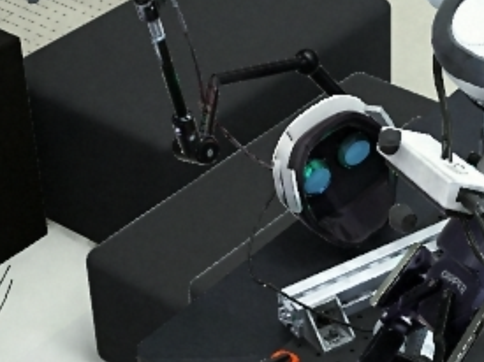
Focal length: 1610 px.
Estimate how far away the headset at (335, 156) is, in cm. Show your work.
Real size ≈ 17.0 cm
Edges: (335, 94), (335, 244)
Apparent size = 244 - 94 = 150 px
Depth = focal length * real size / apparent size = 1610 * 17.0 / 150 = 182.5 cm
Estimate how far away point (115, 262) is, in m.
2.623
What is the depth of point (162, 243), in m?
2.661
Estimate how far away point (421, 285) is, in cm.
120.2
